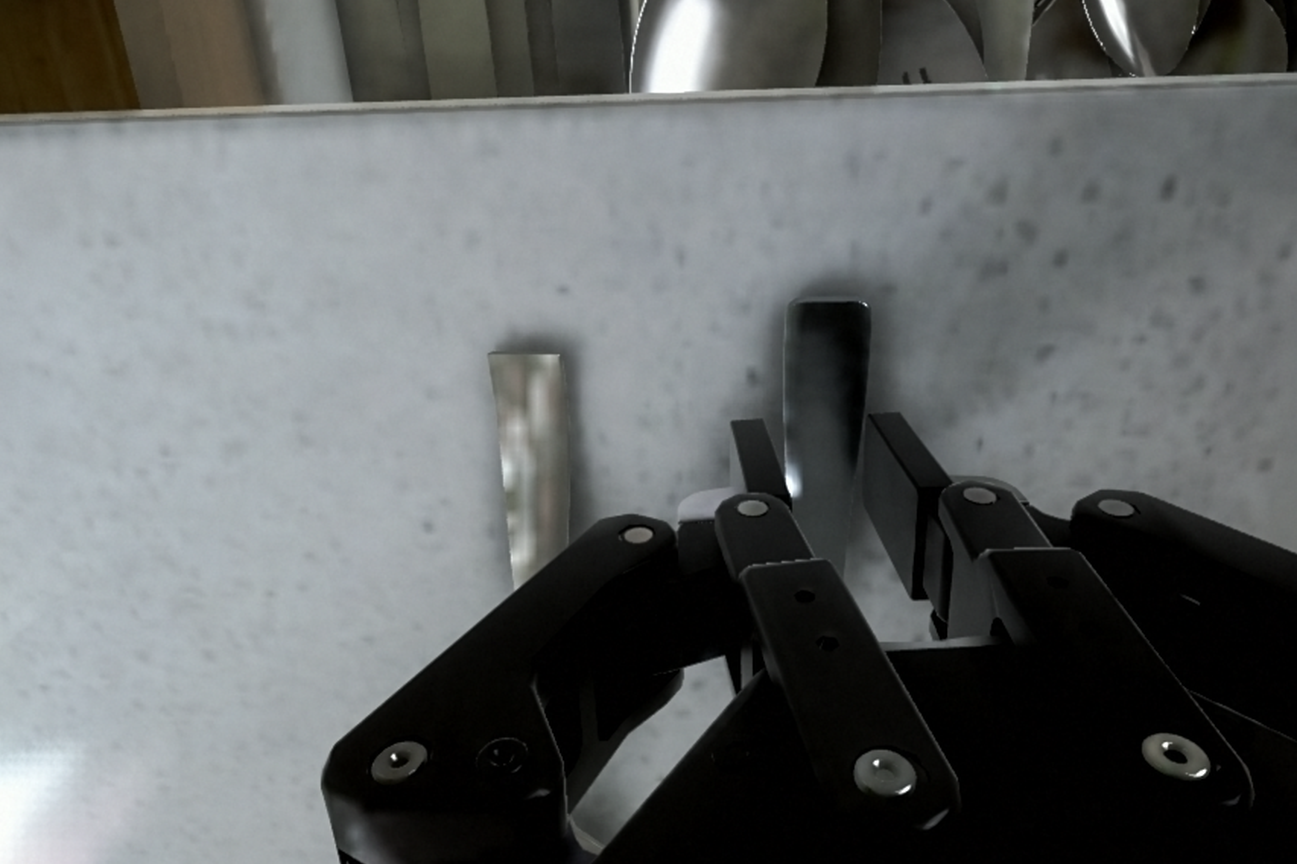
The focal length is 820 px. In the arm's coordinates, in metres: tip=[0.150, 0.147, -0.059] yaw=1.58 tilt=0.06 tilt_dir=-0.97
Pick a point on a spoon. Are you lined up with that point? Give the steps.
Spoon: at (1147, 8)
Spot straight below the gripper: (809, 448)
Gap right in the picture ≈ 0.131 m
Gap up in the picture ≈ 0.089 m
Picture right, in the arm's axes = (cos(yaw), sin(yaw)) = (cos(1.58), sin(1.58)) = (-0.009, 1.000)
Picture up, in the arm's axes = (-sin(yaw), cos(yaw)) = (-1.000, -0.009)
Move = gap right * picture right + gap up * picture up = 0.131 * (-0.009, 1.000) + 0.089 * (-1.000, -0.009) = (-0.090, 0.130) m
Target = tip + move = (0.150, 0.147) + (-0.090, 0.130) = (0.060, 0.277) m
Distance to move = sqrt((-0.090)^2 + 0.130^2) = 0.158 m
Lined up (within 0.02 m)? 0.158 >= 0.02, so no
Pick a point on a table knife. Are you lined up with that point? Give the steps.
Table knife: at (365, 38)
Spot straight below the gripper: (809, 448)
Gap right in the picture ≈ -0.140 m
Gap up in the picture ≈ 0.091 m
Picture right, in the arm's axes = (cos(yaw), sin(yaw)) = (cos(1.58), sin(1.58)) = (-0.009, 1.000)
Picture up, in the arm's axes = (-sin(yaw), cos(yaw)) = (-1.000, -0.009)
Move = gap right * picture right + gap up * picture up = -0.140 * (-0.009, 1.000) + 0.091 * (-1.000, -0.009) = (-0.090, -0.141) m
Target = tip + move = (0.150, 0.147) + (-0.090, -0.141) = (0.060, 0.006) m
Distance to move = sqrt((-0.090)^2 + (-0.141)^2) = 0.167 m
Lined up (within 0.02 m)? 0.167 >= 0.02, so no
